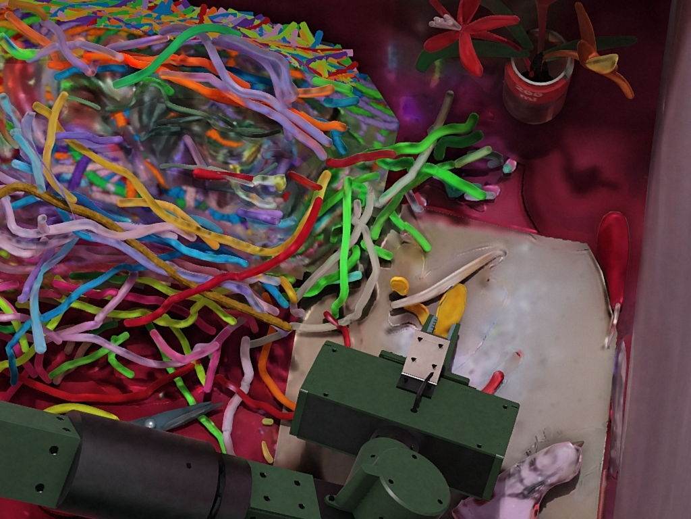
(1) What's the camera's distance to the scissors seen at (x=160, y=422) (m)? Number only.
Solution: 1.34
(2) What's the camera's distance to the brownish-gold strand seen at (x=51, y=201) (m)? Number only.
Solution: 1.24
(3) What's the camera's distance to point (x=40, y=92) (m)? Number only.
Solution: 1.29
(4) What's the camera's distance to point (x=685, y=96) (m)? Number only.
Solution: 1.16
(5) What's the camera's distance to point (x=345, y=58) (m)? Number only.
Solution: 1.40
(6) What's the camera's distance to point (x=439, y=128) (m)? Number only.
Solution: 1.35
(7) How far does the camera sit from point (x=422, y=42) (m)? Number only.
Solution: 1.40
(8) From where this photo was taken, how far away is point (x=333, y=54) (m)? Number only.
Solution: 1.37
